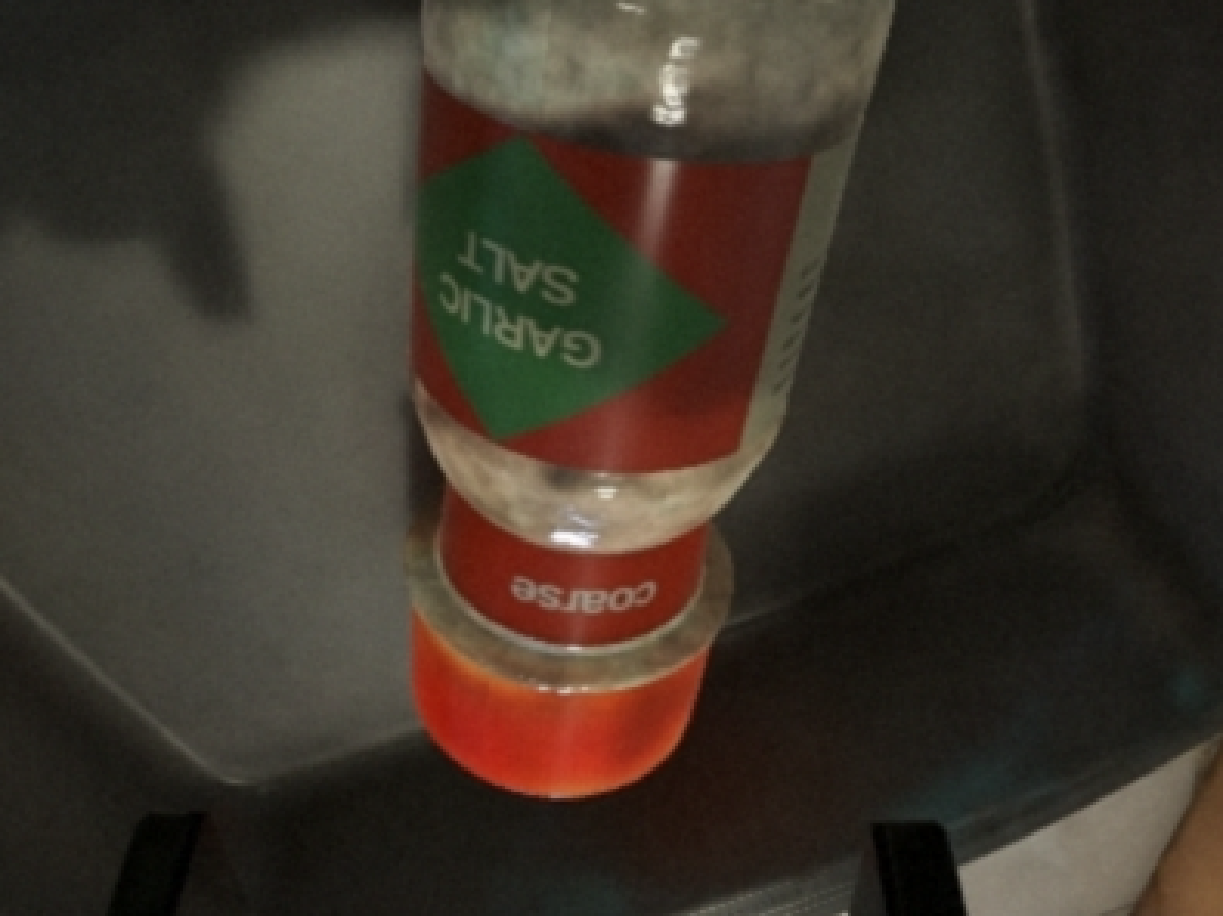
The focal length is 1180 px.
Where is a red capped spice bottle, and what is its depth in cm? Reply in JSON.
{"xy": [716, 109], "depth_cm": 9.3}
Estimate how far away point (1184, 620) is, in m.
0.185
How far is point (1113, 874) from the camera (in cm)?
37.2
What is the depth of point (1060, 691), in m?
0.189
